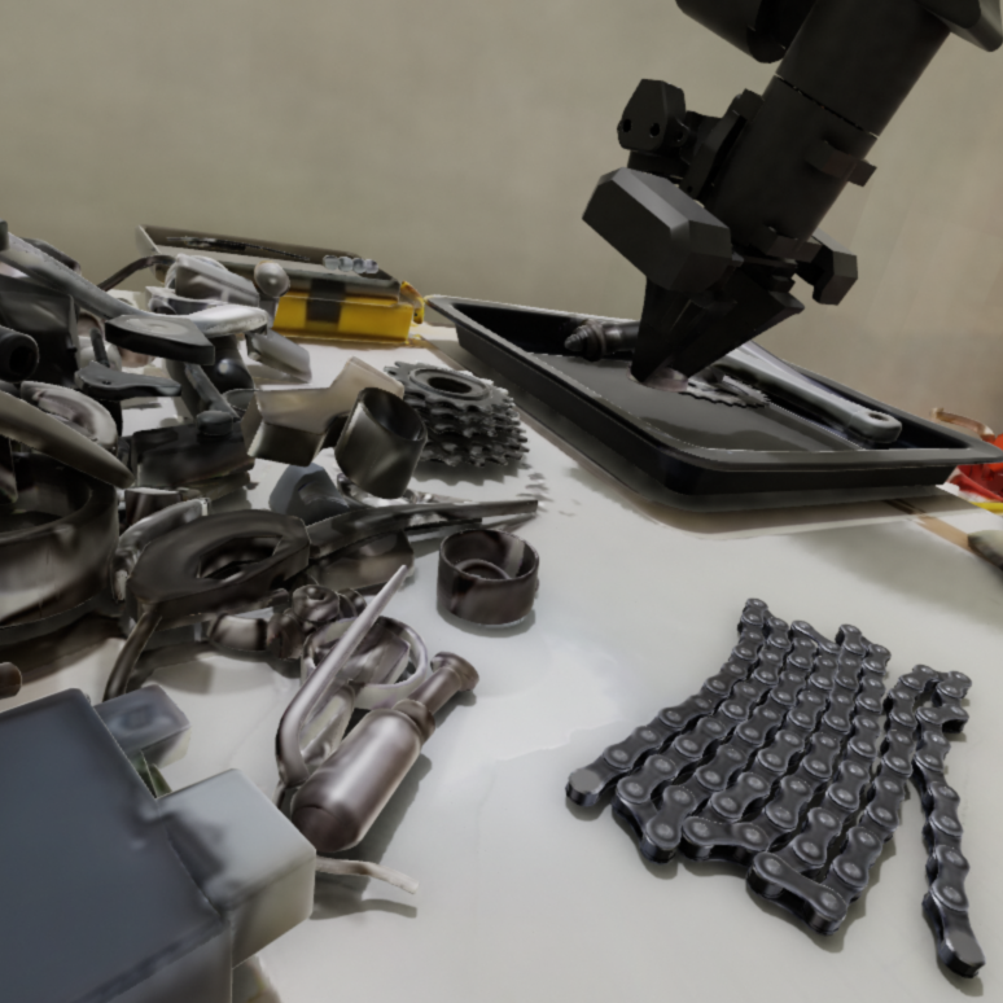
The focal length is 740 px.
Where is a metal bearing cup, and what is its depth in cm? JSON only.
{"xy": [487, 552], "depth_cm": 25.8}
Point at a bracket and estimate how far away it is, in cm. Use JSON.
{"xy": [391, 446], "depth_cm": 23.1}
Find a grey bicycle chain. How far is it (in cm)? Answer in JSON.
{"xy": [827, 693], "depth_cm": 23.2}
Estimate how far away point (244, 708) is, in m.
0.182
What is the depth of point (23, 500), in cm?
21.0
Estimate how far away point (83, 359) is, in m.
0.288
